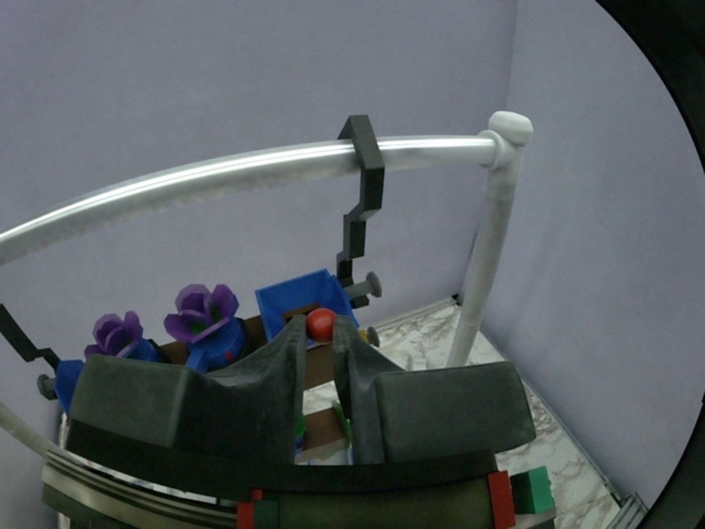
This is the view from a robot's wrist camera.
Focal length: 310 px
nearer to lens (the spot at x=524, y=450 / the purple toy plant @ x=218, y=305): the purple toy plant @ x=218, y=305
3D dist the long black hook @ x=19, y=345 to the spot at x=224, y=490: 22 cm
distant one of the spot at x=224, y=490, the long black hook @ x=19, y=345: the long black hook @ x=19, y=345
